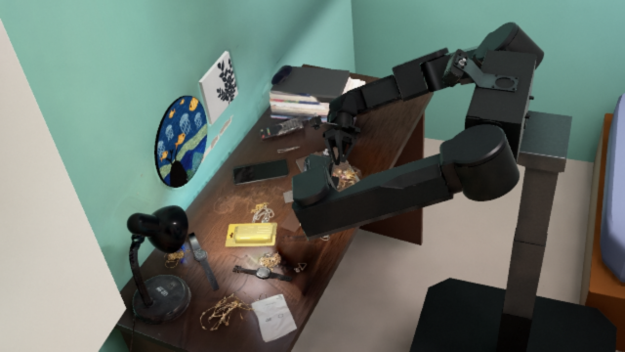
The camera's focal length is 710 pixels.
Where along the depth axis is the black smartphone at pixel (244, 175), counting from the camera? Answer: 2.14 m
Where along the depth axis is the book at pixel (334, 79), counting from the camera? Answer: 2.33 m
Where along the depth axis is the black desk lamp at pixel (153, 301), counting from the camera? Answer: 1.78 m
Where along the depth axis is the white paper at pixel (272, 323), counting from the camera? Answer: 1.73 m
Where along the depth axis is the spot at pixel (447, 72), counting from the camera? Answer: 1.50 m
